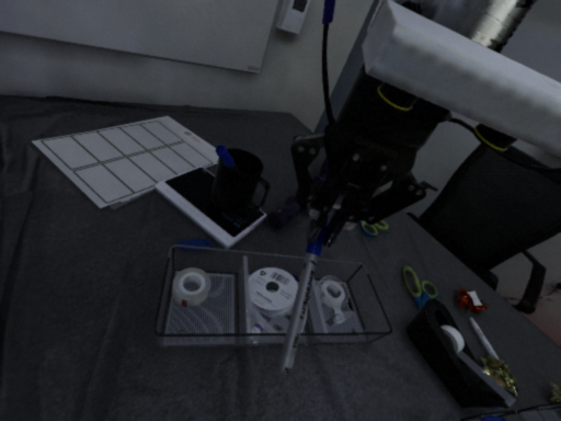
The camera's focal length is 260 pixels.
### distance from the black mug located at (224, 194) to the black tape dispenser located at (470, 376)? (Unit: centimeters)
Around 49.0 centimeters.

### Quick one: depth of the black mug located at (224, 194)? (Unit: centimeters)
It's 47.3 centimeters away.

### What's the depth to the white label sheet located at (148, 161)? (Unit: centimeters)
Estimated at 55.9 centimeters.

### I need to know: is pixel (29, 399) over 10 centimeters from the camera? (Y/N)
Y

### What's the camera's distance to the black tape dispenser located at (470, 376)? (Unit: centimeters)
The camera is 39.7 centimeters from the black tape dispenser located at (470, 376).

